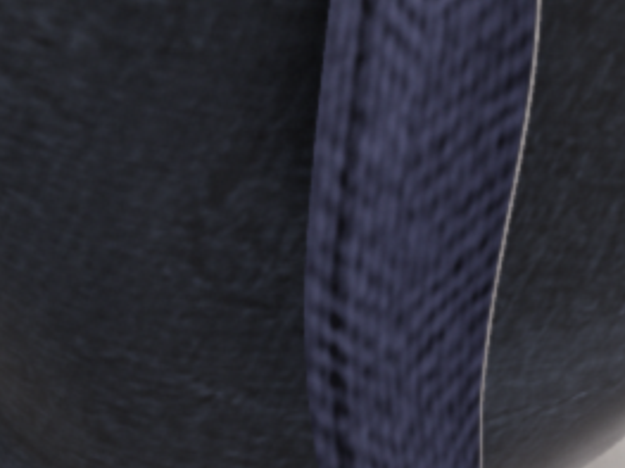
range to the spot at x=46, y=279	13.6 centimetres
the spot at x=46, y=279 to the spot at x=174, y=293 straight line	1.3 centimetres
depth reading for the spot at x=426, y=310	11.6 centimetres
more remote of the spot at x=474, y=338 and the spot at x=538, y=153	the spot at x=538, y=153
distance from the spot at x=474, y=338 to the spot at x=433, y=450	1.1 centimetres
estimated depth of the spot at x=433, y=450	11.8 centimetres
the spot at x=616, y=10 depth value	14.5 centimetres
